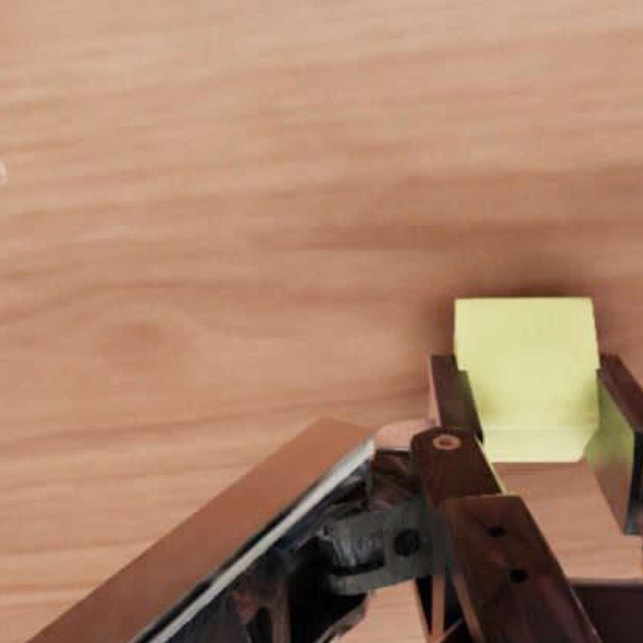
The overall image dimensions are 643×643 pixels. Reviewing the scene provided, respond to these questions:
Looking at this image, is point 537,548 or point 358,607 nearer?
point 537,548

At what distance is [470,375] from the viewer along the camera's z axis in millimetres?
158

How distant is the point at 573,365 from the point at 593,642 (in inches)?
3.35

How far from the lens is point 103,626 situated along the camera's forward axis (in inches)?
3.35

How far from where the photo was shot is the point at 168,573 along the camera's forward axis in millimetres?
93

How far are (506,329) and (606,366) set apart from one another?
0.02 m

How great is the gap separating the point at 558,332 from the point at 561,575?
0.08 m

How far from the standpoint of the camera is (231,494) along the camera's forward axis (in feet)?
0.35

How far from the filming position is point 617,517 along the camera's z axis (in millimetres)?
143

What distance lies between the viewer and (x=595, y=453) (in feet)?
0.51

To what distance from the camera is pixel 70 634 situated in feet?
0.28

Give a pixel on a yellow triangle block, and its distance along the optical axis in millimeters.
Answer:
[558, 346], 159 millimeters

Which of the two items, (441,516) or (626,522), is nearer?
(441,516)

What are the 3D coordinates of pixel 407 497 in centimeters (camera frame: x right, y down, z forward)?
(1.4, 2.7, 12.3)

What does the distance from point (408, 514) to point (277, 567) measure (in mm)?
26

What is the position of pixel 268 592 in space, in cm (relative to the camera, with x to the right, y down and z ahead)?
(-0.7, 3.5, 10.4)

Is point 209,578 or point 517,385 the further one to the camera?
point 517,385

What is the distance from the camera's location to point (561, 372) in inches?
6.16
